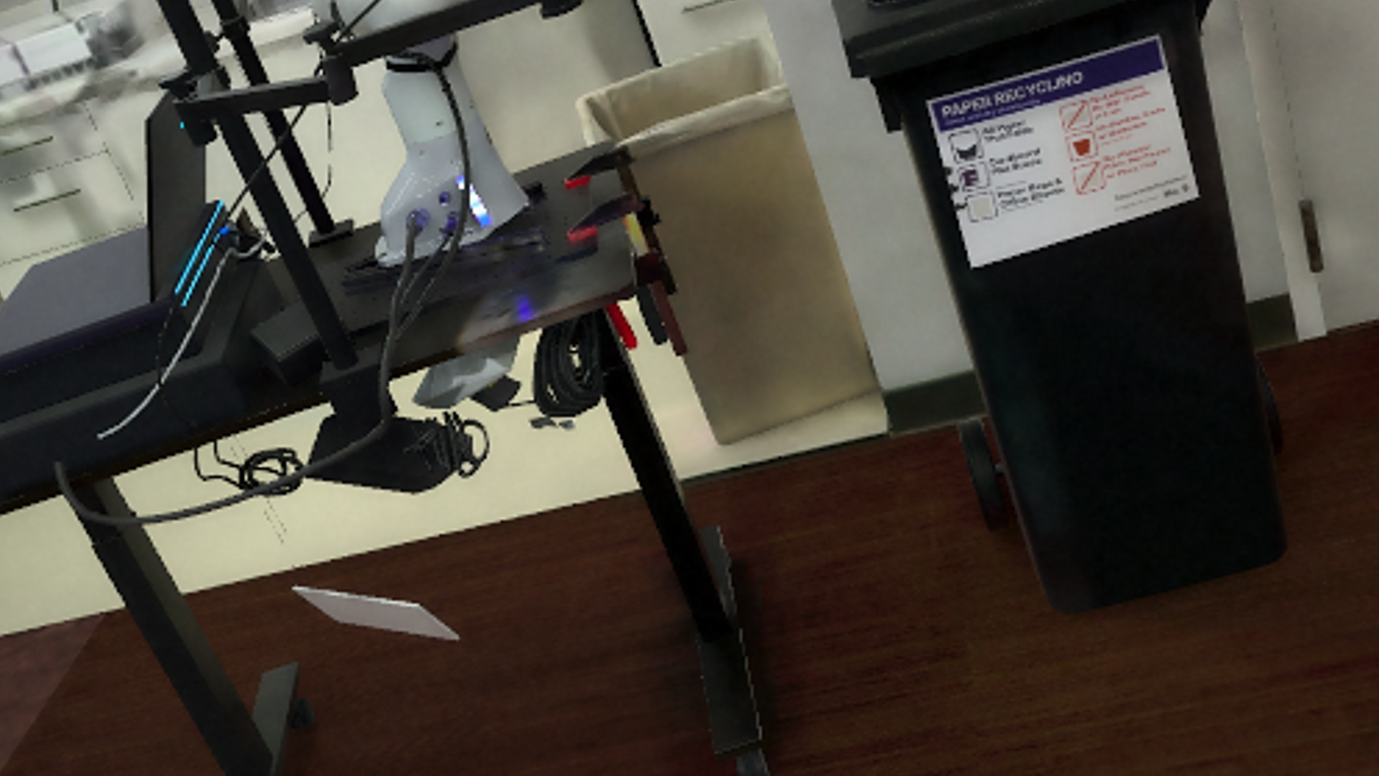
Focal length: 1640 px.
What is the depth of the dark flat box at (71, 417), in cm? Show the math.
Physical size ≈ 13.9 cm
Edges: (51, 358), (87, 464)
Apparent size = √((87 - 51)² + (464 - 358)²) = 112 px
Depth = focal length · physical size / apparent size = 1640 · 13.9 / 112 = 203.5 cm
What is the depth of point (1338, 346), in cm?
289.7
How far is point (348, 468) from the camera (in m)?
2.15
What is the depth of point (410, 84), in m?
2.15
